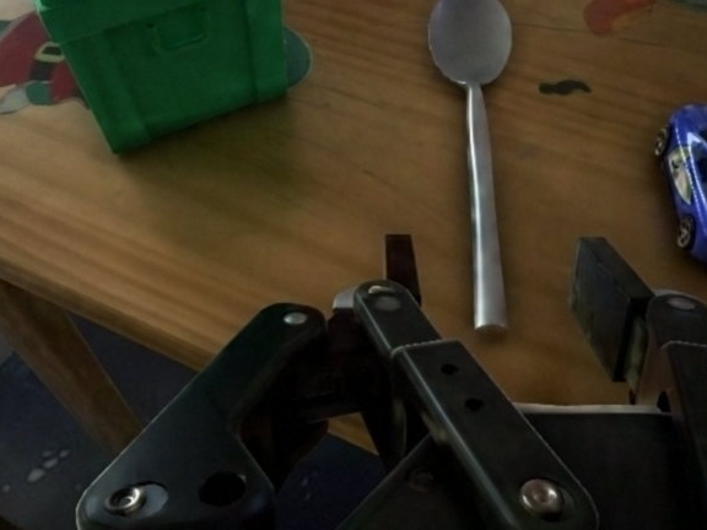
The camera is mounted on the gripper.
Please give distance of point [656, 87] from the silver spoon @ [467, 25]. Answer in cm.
8.2 centimeters
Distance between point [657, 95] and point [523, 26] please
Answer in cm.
6.7 centimeters
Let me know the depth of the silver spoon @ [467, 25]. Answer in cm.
26.4 centimeters
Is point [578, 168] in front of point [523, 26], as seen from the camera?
yes
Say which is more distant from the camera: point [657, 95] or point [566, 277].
point [657, 95]
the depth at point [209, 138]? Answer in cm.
23.6 centimeters
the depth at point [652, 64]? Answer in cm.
25.9 centimeters
